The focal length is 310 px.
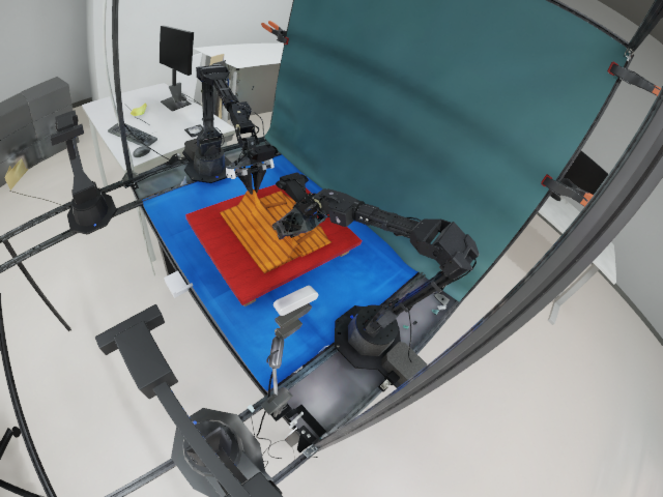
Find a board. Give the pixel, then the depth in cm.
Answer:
(213, 229), 95.0 cm

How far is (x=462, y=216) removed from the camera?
0.948 meters

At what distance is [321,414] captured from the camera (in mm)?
719

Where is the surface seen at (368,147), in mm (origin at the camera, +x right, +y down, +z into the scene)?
(137, -375, 1111)

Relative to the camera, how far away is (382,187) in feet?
3.746

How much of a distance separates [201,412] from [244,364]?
0.590 feet

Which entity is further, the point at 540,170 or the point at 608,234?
the point at 540,170

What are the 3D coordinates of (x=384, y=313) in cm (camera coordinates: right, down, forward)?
(12.8, 15.6, 73.2)

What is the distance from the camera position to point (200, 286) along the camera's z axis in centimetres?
88.3

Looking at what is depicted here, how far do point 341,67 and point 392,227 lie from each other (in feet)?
2.496

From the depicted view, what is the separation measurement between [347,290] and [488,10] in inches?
37.81

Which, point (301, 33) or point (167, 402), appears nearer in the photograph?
point (167, 402)

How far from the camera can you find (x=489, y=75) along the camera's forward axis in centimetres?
69.2

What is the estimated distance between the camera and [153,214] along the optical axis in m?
1.021

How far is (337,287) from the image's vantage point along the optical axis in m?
1.008

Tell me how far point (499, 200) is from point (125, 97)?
2.272 meters

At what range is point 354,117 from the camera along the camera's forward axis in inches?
42.97

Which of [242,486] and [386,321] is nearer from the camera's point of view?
[242,486]
